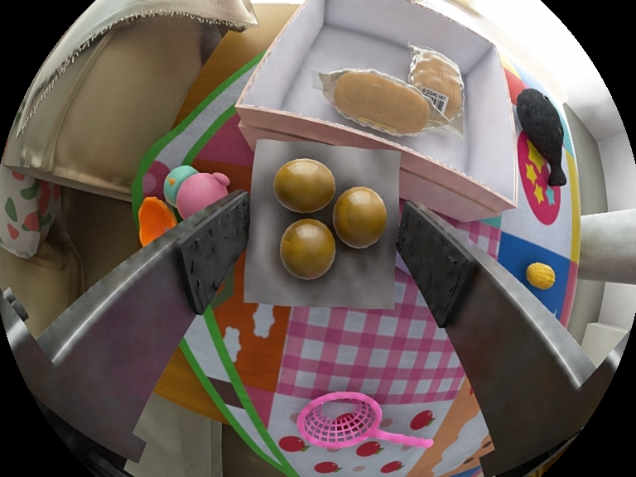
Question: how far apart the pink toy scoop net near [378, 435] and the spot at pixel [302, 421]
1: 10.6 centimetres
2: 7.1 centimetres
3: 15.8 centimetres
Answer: 2: 7.1 centimetres

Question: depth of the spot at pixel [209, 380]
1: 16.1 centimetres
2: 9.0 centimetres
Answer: 1: 16.1 centimetres

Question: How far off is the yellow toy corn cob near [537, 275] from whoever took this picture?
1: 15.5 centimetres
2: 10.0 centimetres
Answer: 1: 15.5 centimetres

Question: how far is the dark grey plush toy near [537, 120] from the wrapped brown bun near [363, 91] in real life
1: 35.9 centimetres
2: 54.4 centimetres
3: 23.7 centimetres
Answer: 3: 23.7 centimetres

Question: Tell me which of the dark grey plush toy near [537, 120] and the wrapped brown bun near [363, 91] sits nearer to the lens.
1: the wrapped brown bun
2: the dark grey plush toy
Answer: 1: the wrapped brown bun

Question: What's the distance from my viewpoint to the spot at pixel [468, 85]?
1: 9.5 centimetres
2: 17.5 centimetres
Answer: 2: 17.5 centimetres

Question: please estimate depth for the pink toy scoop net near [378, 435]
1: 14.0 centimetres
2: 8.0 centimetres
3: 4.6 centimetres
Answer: 1: 14.0 centimetres

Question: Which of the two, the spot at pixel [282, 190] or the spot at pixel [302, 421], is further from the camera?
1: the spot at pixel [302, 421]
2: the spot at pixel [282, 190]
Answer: 1: the spot at pixel [302, 421]

